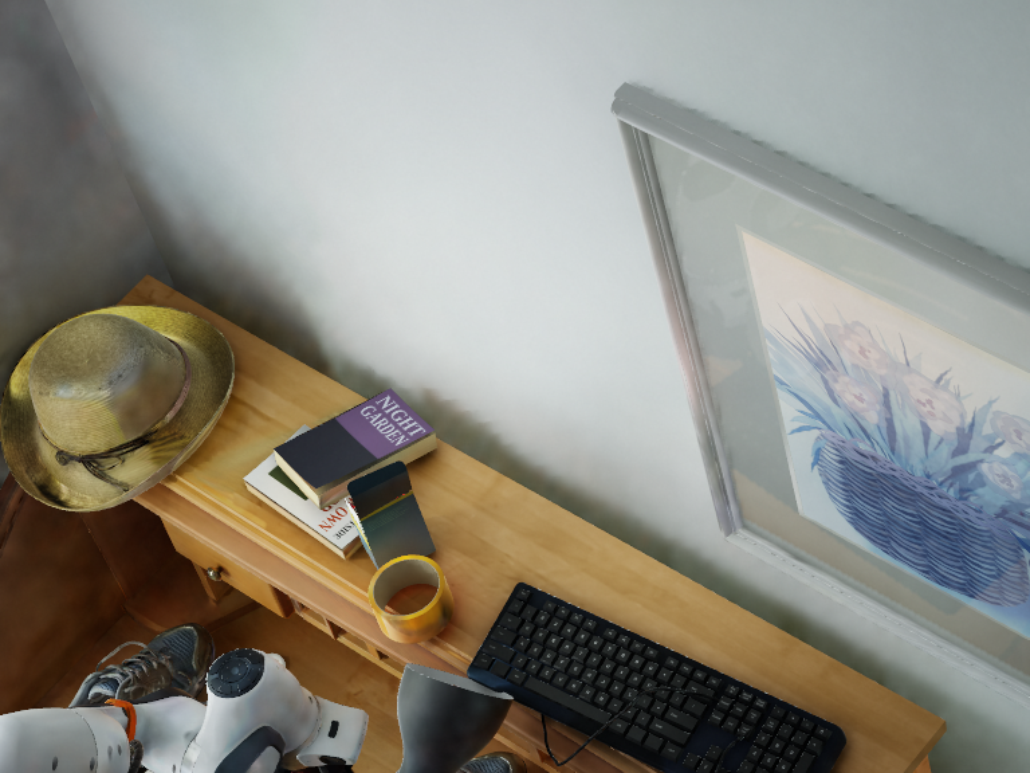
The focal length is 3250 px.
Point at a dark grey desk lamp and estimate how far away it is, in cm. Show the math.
Position in the image: (443, 714)
Opposite edges: (397, 715), (490, 740)
Size in the image = sqrt((490 - 397)^2 + (740 - 715)^2) = 96 px
Physical size ≈ 10.8 cm
Distance from the camera = focal length * physical size / size in the image = 3250 * 10.8 / 96 = 365.6 cm
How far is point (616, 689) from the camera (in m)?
3.625
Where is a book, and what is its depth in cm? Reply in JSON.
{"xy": [280, 487], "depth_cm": 391.2}
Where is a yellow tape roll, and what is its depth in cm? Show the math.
Position in the image: (425, 569)
Opposite edges: (394, 558), (427, 639)
Size in the image = sqrt((427 - 394)^2 + (639 - 558)^2) = 87 px
Physical size ≈ 10.4 cm
Distance from the camera = focal length * physical size / size in the image = 3250 * 10.4 / 87 = 388.5 cm
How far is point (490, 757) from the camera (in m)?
4.076
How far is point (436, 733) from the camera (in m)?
3.575
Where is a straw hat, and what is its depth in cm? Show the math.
Position in the image: (73, 396)
Opposite edges: (22, 488), (195, 315)
Size in the image = sqrt((195 - 22)^2 + (488 - 315)^2) = 245 px
Physical size ≈ 30.8 cm
Distance from the camera = focal length * physical size / size in the image = 3250 * 30.8 / 245 = 408.6 cm
